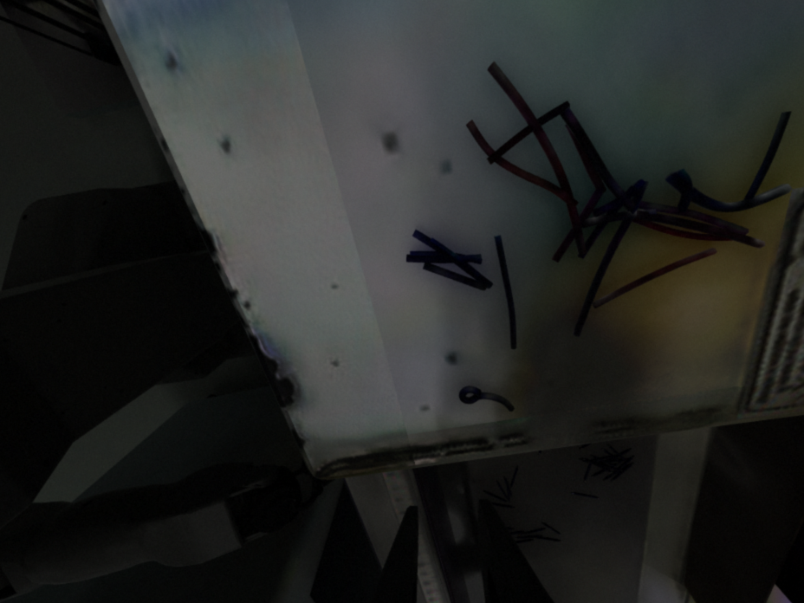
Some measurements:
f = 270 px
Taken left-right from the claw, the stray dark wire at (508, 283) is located 0.02 m right.
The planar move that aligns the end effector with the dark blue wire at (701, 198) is 0.07 m right and 0.10 m up.
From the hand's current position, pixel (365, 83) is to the left.
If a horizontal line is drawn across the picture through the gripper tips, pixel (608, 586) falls below it.
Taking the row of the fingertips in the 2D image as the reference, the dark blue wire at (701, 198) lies above it.
